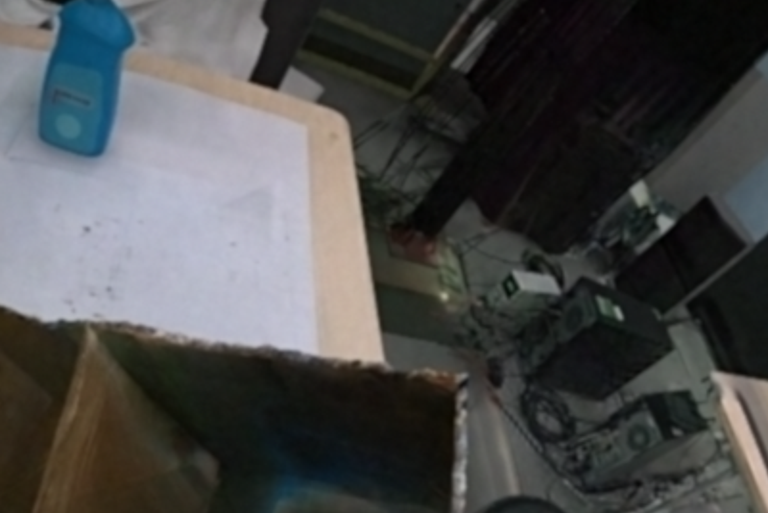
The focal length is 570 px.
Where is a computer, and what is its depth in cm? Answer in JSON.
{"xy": [588, 314], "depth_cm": 159.8}
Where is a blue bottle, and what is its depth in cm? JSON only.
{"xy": [98, 58], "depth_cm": 43.8}
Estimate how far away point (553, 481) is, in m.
1.588
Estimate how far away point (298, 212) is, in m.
0.656
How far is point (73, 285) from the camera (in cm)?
44.6
